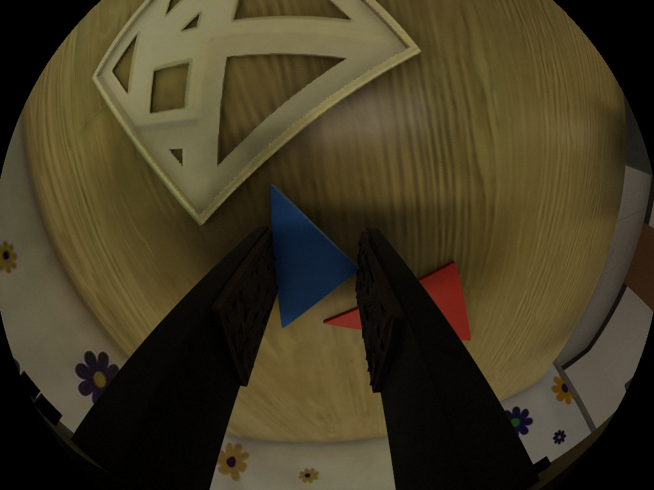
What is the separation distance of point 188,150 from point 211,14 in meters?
0.07

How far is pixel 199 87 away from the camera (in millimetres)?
74

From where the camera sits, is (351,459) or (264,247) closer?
(264,247)

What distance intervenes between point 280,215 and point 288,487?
38.2cm

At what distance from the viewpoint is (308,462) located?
23.4cm

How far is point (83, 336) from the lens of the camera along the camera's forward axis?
0.14 meters

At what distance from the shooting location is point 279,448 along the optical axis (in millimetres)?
265

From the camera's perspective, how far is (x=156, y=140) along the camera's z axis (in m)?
0.08

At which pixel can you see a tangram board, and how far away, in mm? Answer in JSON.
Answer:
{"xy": [375, 41], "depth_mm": 67}

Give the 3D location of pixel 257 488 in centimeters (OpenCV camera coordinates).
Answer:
(-10.4, 36.6, 19.3)

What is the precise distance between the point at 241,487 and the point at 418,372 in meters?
0.42

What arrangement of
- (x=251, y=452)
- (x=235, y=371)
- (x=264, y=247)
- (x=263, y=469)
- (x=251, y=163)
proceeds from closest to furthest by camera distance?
1. (x=235, y=371)
2. (x=264, y=247)
3. (x=251, y=163)
4. (x=263, y=469)
5. (x=251, y=452)

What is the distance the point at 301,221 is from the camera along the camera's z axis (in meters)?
0.07

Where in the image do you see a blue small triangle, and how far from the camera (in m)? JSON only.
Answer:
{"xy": [302, 258], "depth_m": 0.078}

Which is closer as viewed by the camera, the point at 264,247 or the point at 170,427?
the point at 170,427

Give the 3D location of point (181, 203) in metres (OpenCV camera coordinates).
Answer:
(-0.071, -0.020, 0.096)

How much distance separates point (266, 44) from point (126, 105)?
83mm

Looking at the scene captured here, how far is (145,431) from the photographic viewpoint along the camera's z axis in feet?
0.05

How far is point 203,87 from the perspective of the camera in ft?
0.24
